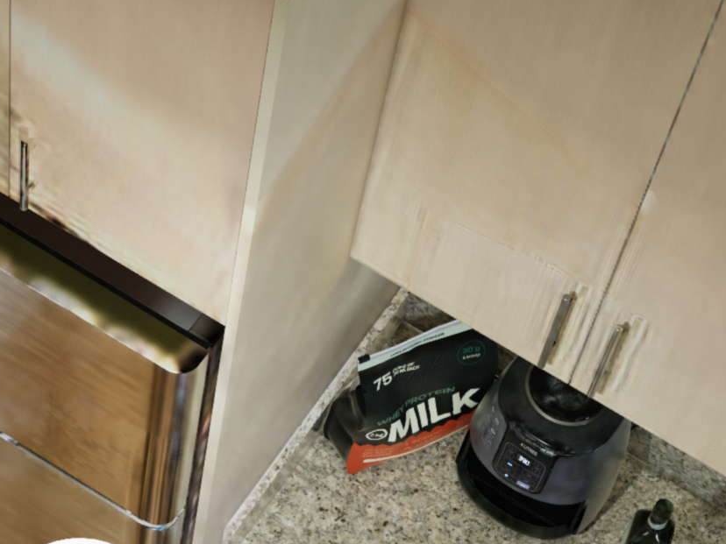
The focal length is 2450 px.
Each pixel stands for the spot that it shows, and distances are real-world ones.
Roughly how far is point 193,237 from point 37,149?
261 millimetres

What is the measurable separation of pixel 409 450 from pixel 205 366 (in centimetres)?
88.4

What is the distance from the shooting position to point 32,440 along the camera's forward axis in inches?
154.59

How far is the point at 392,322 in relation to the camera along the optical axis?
4.476 meters

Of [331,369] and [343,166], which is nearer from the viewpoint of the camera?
[343,166]

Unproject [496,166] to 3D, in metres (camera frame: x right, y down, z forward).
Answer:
(0.193, -0.153, 3.534)

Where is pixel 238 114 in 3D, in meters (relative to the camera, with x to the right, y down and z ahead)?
(-0.157, -0.199, 3.090)

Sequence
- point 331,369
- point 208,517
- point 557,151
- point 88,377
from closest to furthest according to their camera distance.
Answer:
1. point 557,151
2. point 88,377
3. point 208,517
4. point 331,369

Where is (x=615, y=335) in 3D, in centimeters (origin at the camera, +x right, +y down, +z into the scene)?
(37.4, 9.5, 362.5)

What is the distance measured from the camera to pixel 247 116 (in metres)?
3.081

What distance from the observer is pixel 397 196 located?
372.9cm

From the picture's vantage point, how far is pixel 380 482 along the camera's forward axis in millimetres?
4382

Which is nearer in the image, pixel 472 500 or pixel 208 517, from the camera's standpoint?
pixel 208 517

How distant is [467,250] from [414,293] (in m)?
0.197

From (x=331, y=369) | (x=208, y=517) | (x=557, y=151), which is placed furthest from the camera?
(x=331, y=369)

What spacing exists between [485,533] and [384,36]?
4.202 ft

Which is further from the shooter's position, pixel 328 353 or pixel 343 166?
pixel 328 353

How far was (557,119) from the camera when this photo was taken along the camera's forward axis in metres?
3.380

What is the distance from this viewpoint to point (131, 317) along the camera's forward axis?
139.56 inches

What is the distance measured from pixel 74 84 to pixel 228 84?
0.956ft

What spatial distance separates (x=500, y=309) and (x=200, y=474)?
0.557m

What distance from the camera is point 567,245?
3582mm

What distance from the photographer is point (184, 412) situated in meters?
3.613
